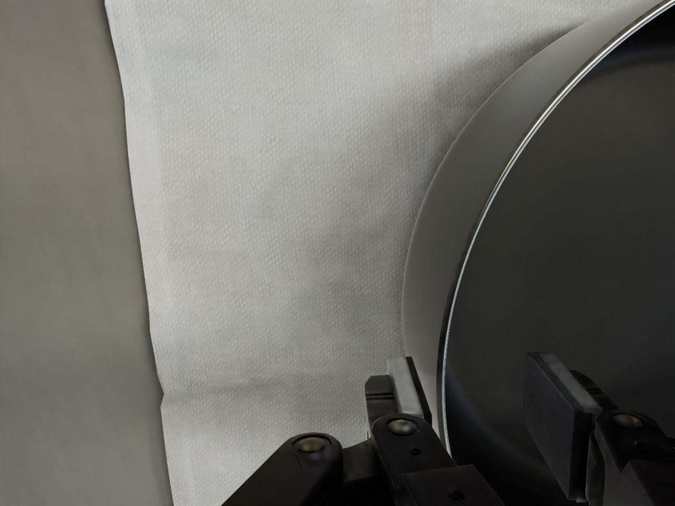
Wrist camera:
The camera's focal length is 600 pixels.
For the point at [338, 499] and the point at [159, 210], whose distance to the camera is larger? point at [159, 210]
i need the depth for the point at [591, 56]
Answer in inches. 6.3
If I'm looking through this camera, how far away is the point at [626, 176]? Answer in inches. 10.5
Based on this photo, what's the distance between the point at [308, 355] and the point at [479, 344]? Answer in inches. 3.1
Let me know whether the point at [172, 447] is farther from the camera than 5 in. Yes.
